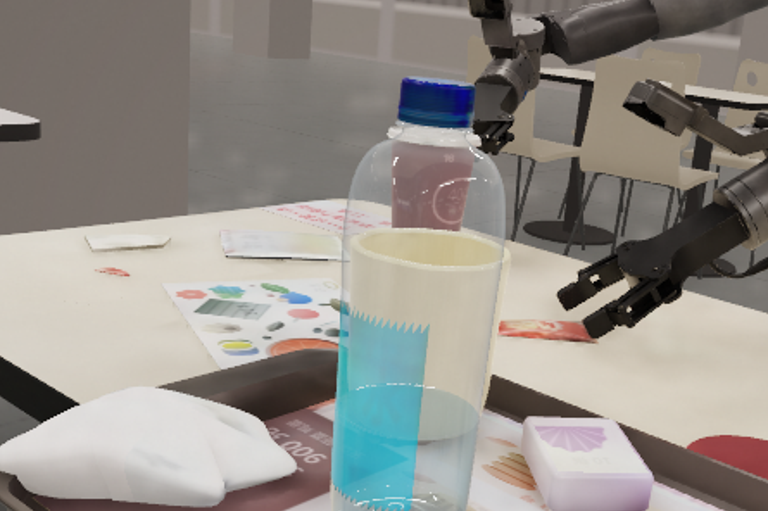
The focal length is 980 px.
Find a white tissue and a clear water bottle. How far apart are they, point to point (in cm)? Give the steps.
White tissue: pixel (80, 442), depth ≈ 43.6 cm
Clear water bottle: pixel (385, 460), depth ≈ 41.5 cm
Offset in the image plane ≈ 13.8 cm
Depth offset = 43.6 - 41.5 = 2.1 cm
Distance = √(offset in the image plane² + depth offset²) = √(13.8² + 2.1²) = 14.0 cm
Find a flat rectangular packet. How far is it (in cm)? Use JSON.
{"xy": [308, 251], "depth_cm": 92.1}
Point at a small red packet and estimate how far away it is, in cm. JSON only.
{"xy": [547, 325], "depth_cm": 78.2}
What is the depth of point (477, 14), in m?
1.064
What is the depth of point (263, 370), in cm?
58.5
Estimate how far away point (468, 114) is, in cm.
39.6
